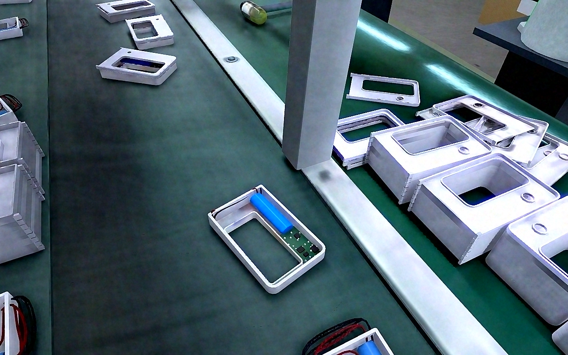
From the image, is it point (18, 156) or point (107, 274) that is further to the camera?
point (18, 156)

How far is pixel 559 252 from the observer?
0.31 m

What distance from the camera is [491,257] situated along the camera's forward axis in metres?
0.30

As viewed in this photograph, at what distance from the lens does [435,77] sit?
0.54 metres

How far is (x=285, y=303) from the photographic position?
28.2cm

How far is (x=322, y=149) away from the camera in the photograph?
38.0 cm

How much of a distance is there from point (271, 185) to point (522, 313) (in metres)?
0.24

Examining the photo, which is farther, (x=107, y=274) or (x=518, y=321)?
(x=107, y=274)

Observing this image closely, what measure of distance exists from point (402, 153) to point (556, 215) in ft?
0.43

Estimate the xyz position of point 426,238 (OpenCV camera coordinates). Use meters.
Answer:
(0.129, 0.055, 0.322)

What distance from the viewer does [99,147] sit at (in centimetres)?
42.2

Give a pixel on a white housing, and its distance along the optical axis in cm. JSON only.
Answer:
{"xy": [224, 215], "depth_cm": 34.3}

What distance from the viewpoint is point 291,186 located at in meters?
0.38

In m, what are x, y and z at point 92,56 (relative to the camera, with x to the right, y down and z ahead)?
(-0.321, -0.202, 0.596)

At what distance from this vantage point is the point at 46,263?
299mm

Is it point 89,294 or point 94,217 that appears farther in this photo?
point 94,217

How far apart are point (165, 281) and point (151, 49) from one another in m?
0.46

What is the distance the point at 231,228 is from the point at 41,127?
0.968 ft
